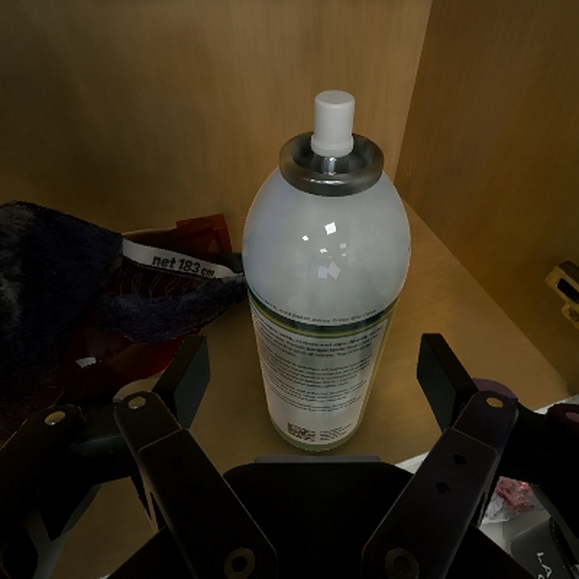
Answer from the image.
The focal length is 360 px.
Edge to edge, the spray can spans 59 millimetres.
The spray can lies at roughly 133 millimetres from the camera.
